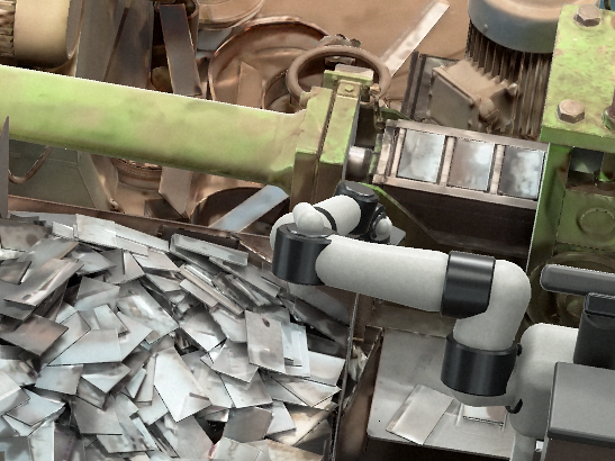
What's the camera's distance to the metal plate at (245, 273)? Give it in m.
4.34 m
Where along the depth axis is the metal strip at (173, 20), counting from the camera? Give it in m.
5.79 m
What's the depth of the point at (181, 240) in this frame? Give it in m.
4.35 m
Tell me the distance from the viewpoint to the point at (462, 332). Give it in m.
3.75 m
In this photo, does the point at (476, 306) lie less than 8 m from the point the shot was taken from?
yes
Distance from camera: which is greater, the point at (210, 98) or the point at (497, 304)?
the point at (210, 98)
